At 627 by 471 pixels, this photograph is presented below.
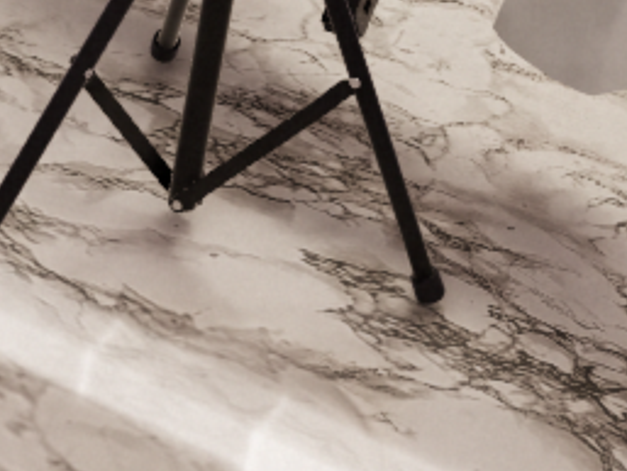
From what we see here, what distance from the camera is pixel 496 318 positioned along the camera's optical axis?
64.75 inches

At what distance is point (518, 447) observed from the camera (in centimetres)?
155.9

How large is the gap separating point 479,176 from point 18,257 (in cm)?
32.4

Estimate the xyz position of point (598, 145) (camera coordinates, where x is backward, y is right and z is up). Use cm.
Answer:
(-180.1, 19.1, 6.0)

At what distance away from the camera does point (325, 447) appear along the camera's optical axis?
1531mm

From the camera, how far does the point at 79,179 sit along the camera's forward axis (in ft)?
5.510

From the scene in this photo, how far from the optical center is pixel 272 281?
5.365 ft

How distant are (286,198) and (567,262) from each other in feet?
0.597

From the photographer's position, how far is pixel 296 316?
5.297 ft

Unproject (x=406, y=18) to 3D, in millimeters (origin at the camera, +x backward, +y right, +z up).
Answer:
(-1878, 65, 152)

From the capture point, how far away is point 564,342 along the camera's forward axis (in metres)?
1.638

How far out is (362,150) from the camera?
69.00 inches

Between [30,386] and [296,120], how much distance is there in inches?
8.84

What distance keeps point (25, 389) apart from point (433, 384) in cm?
24.5

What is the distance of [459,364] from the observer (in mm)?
1606

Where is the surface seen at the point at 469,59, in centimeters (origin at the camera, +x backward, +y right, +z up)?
(-185.2, 10.8, 12.1)
